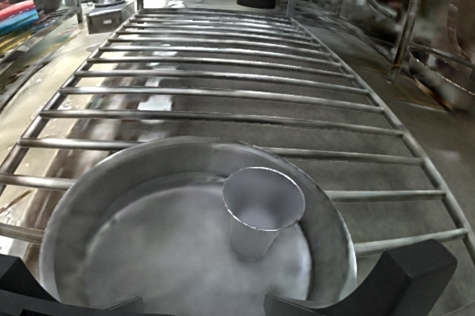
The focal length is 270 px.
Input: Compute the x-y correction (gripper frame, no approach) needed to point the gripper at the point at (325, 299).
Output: right 9.7 cm, down 3.5 cm
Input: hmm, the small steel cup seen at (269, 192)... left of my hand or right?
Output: right
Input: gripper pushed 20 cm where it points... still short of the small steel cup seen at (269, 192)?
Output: no
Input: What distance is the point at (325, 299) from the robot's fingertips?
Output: roughly 10.5 cm
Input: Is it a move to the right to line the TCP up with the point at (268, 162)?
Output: yes
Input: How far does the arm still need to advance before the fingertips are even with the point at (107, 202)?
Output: roughly 12.5 cm
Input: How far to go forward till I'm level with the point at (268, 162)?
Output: roughly 15.8 cm
